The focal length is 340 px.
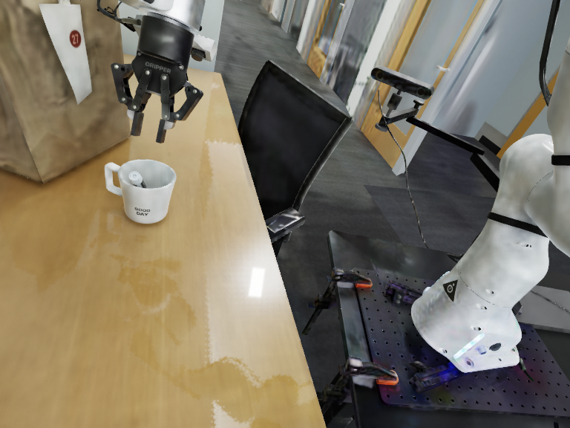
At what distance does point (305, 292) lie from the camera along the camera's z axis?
5.543 feet

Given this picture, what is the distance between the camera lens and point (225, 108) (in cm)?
114.9

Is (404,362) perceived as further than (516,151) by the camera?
Yes

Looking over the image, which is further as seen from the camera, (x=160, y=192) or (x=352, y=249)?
(x=352, y=249)

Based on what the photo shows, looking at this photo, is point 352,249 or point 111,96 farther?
point 352,249

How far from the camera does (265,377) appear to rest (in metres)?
0.486

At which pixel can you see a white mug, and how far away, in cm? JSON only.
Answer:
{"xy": [136, 208], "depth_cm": 61.9}

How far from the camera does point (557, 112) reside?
0.399 metres

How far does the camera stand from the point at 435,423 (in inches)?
22.14

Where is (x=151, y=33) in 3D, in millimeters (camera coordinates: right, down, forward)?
(-192, -259, 501)

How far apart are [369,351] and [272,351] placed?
8.61 inches

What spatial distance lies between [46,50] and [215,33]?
2.741 ft

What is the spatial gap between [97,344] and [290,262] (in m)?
1.390

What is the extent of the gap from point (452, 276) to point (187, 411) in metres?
0.473

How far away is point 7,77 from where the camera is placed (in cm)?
53.9

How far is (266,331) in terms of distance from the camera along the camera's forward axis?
543 mm

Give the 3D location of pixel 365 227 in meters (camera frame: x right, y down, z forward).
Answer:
(0.548, 0.090, 2.271)

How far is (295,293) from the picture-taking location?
1666 millimetres
